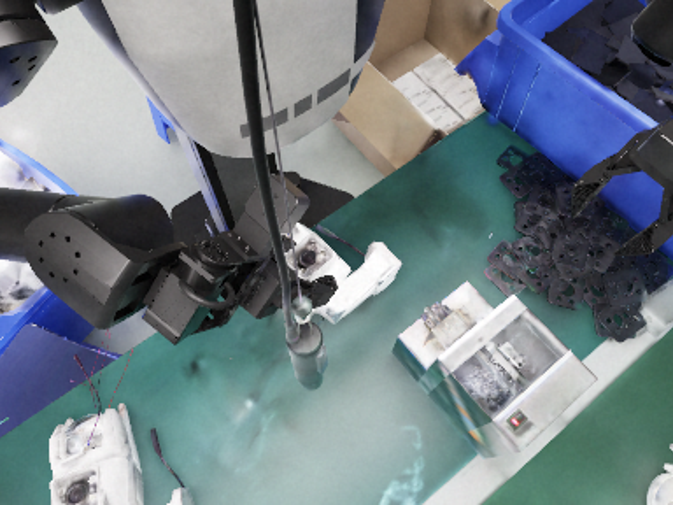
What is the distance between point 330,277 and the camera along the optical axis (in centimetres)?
67.7

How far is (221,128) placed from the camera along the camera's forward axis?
49.7cm

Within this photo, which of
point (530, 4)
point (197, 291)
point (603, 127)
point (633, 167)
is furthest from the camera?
point (530, 4)

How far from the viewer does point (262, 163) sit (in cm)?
22.7

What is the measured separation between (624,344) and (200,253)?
652mm

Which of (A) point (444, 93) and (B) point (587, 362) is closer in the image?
(B) point (587, 362)

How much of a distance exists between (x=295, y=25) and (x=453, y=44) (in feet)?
4.941

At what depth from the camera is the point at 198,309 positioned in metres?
0.463

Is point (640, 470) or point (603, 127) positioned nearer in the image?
point (640, 470)

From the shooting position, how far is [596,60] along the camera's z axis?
34.87 inches

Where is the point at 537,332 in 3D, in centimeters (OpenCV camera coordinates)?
(25.1, 10.0, 65.4)

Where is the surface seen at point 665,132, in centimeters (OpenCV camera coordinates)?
(29.7, -10.9, 47.7)

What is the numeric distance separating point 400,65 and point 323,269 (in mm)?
1336

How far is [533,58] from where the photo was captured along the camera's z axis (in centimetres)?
80.1

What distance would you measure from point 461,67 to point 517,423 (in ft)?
2.090

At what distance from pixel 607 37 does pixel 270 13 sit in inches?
30.95

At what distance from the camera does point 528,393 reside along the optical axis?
0.597 metres

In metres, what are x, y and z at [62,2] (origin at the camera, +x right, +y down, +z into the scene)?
(-0.187, -0.170, 0.344)

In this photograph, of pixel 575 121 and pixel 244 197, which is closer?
pixel 575 121

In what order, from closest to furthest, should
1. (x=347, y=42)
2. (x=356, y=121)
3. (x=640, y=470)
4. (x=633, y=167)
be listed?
(x=347, y=42), (x=633, y=167), (x=640, y=470), (x=356, y=121)

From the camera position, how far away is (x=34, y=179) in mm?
1499

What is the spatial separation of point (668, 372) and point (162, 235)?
28.75 inches

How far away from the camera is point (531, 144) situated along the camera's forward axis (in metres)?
0.922
